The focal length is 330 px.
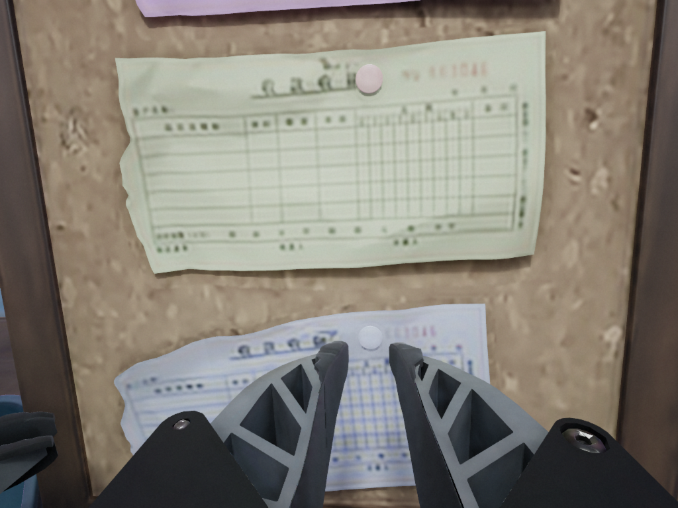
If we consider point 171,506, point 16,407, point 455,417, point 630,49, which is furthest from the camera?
point 16,407

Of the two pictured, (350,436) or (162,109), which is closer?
(162,109)

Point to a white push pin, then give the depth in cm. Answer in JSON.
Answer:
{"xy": [370, 335], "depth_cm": 14.4}

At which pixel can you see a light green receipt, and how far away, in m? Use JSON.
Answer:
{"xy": [398, 196], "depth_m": 0.134}

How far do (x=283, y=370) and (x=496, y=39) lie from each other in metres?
0.139

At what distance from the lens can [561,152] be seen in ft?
0.432

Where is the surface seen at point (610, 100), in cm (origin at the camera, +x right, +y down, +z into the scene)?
(10.4, -5.9, 12.8)

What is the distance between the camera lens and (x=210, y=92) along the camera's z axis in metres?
0.133

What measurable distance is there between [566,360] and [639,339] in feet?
0.094

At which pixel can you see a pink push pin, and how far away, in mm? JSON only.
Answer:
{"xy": [368, 73], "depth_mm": 128}

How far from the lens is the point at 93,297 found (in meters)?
0.154

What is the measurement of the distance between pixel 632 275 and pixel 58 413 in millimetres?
267

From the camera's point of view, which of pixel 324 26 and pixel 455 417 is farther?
pixel 324 26

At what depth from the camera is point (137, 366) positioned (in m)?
0.147

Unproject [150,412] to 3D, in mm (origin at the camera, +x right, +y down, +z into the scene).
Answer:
(-87, 73, 153)

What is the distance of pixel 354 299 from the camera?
0.478 feet

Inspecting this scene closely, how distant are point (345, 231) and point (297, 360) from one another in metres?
0.060

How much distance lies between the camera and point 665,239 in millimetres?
130

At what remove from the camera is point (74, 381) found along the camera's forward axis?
161 millimetres

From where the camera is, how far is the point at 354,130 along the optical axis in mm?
133
